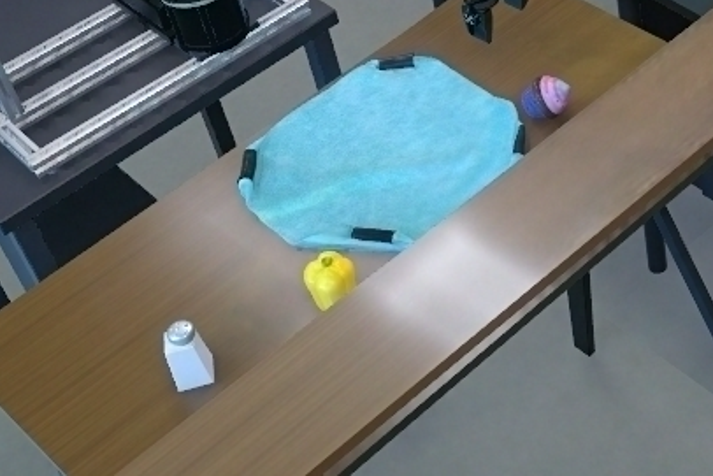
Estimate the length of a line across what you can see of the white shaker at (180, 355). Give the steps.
Physical span ≈ 4.2 cm
Edges: (166, 361), (206, 347)
Span in pixels = √((206 − 166)² + (361 − 347)²) = 42 px
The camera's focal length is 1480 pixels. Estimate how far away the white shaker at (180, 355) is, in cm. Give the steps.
Distance from the camera = focal length × physical span ÷ span in pixels = 1480 × 4.2 ÷ 42 = 148.0 cm
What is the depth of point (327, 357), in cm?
127.4
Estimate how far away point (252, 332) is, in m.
1.48
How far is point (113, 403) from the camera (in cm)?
143.2
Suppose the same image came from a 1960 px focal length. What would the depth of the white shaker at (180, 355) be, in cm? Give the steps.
Distance from the camera = focal length × physical span ÷ span in pixels = 1960 × 4.2 ÷ 42 = 196.0 cm
